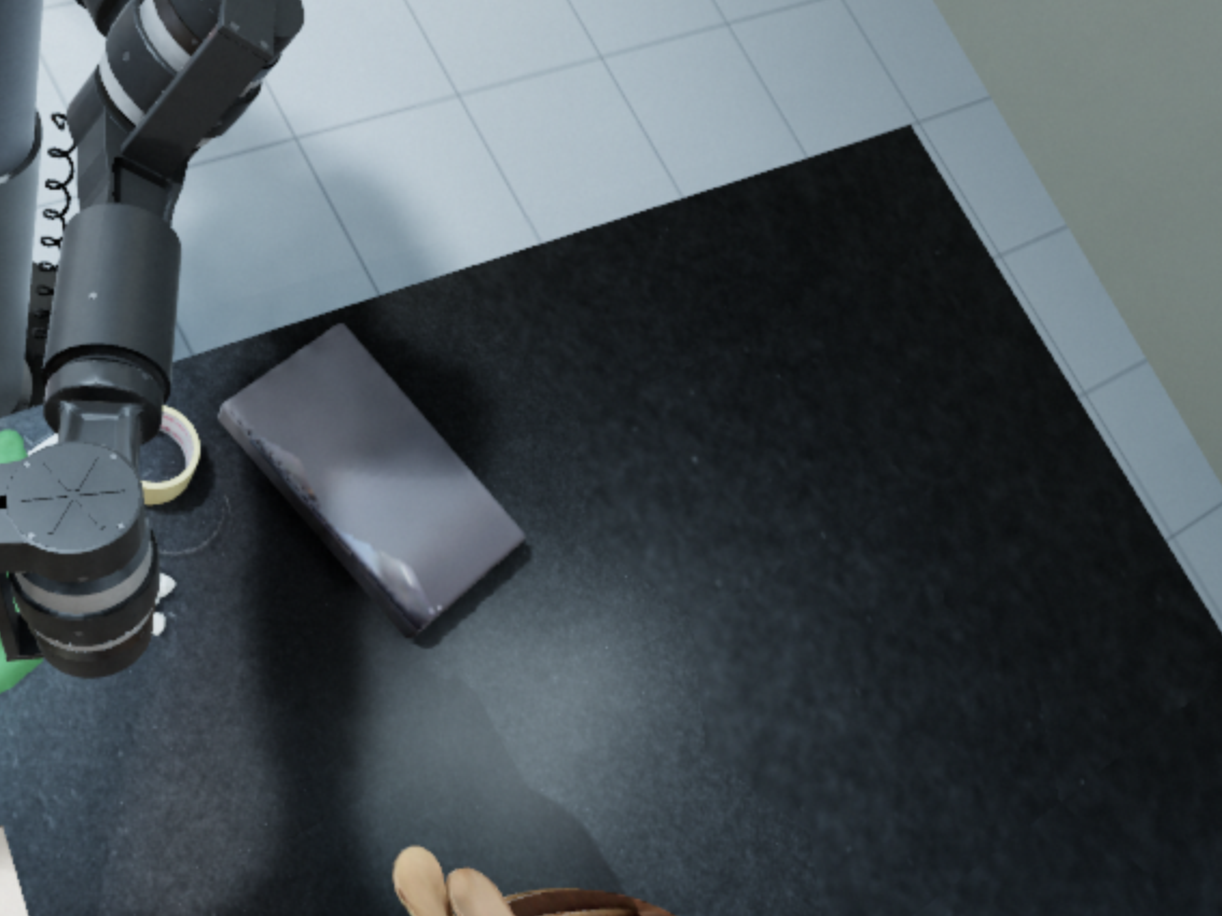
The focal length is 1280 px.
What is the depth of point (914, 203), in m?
1.858
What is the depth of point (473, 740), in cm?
135.4
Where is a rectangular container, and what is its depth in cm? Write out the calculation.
Position in the image: (341, 434)
Edge pixels: (277, 366), (467, 588)
Size in the image = √((467 - 277)² + (588 - 366)²) = 292 px
True size ≈ 31.4 cm
Depth = focal length · true size / size in the image = 1280 · 31.4 / 292 = 137.6 cm
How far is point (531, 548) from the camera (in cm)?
145.3
